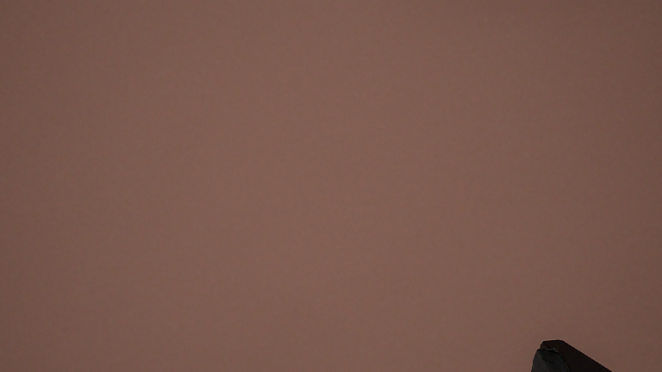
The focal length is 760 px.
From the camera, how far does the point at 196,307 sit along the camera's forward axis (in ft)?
0.498

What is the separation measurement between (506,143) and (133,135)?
0.076 metres

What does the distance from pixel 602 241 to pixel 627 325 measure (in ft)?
0.054

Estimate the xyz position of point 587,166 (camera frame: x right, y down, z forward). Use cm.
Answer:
(5.0, -0.4, 14.8)

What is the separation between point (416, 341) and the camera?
0.482 ft

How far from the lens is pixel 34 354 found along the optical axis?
0.505 ft

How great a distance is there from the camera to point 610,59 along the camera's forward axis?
150 mm

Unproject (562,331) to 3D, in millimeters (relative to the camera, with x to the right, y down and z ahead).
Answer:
(44, 27, 145)

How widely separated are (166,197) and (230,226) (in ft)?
0.048

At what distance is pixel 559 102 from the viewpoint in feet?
0.491

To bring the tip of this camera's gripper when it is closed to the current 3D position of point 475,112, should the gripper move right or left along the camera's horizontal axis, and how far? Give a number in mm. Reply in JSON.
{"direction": "right", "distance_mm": 29}

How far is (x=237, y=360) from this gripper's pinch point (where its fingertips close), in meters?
0.056

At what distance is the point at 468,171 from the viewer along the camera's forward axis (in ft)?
0.491

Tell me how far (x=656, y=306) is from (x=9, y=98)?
0.447 ft

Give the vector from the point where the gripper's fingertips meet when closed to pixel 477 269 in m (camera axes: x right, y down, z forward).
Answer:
(0.029, -0.012, 0.050)

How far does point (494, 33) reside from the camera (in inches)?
6.01

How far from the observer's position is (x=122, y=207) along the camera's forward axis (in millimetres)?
156

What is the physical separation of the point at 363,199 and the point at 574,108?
45mm

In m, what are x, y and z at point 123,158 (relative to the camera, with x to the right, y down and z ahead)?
(-0.043, -0.006, 0.157)

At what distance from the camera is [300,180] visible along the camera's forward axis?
0.153m

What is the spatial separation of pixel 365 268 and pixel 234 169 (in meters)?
0.033
